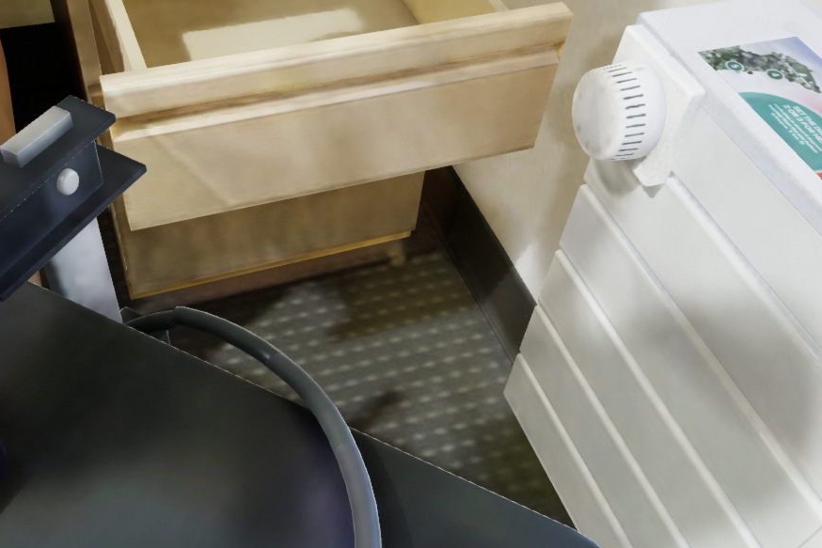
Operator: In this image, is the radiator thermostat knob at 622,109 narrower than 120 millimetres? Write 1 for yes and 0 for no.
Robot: 1
